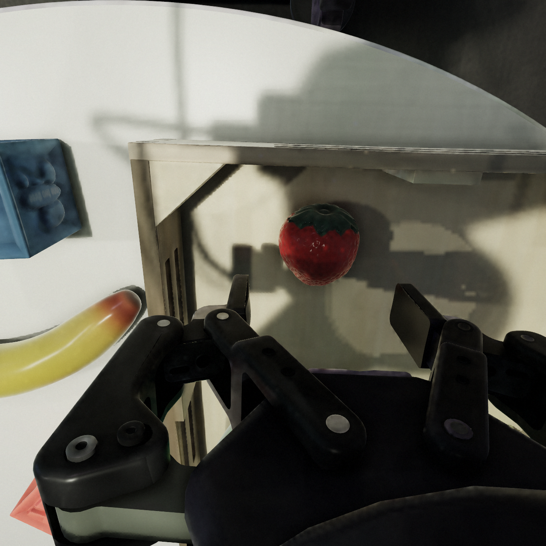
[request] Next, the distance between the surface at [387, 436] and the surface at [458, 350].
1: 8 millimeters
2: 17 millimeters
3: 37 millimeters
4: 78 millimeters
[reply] 3
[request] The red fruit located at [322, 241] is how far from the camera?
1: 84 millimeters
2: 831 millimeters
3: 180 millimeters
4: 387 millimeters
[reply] 3
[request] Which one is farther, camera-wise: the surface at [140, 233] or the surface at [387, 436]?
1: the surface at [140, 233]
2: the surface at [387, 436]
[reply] 1
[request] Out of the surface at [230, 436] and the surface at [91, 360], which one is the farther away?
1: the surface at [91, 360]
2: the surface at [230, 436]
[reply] 1
